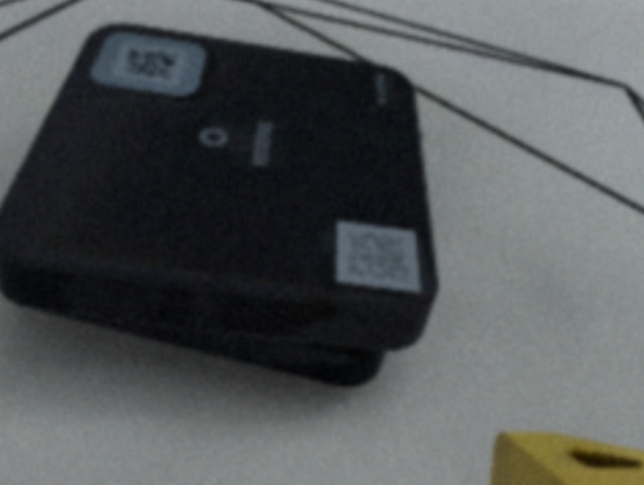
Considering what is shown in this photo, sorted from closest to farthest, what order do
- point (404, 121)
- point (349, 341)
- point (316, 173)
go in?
point (349, 341) → point (316, 173) → point (404, 121)

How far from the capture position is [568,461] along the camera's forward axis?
0.06 meters

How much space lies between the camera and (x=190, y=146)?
0.645 feet

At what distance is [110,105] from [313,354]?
9.2cm

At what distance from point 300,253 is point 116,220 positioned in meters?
0.04

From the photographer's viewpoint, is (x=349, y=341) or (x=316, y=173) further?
(x=316, y=173)

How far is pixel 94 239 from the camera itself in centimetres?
16.6

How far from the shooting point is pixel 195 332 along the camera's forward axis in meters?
0.19

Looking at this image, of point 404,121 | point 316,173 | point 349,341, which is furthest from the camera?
point 404,121

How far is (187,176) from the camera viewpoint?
187 mm

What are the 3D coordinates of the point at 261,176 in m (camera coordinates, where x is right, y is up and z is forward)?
(-0.017, 0.018, 0.192)

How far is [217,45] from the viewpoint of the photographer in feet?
0.77

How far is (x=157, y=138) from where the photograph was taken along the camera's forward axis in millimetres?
197

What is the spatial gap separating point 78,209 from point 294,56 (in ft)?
0.33

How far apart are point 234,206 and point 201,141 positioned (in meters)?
0.03

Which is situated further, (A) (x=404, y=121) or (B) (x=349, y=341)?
(A) (x=404, y=121)

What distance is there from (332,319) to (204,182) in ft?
0.17

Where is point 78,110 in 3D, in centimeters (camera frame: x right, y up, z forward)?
(-6.9, 3.7, 19.9)

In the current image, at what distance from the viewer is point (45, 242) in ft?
0.54

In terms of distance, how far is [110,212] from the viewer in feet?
0.57

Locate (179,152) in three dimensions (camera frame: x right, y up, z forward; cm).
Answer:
(-3.9, 2.5, 19.4)

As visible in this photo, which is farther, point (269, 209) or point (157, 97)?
point (157, 97)
